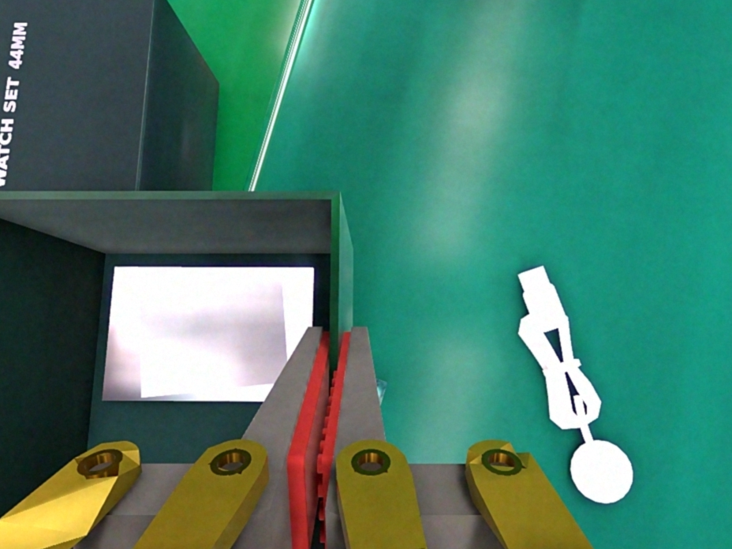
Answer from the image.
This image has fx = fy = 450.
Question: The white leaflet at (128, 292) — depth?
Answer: 18.6 centimetres, roughly.

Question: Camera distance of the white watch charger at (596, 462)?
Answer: The white watch charger at (596, 462) sits about 21.1 centimetres away.

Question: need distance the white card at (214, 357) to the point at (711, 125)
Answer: 28.0 centimetres or so.

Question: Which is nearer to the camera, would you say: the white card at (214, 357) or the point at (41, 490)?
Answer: The point at (41, 490), I think.

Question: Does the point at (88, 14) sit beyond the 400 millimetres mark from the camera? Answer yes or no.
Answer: No.

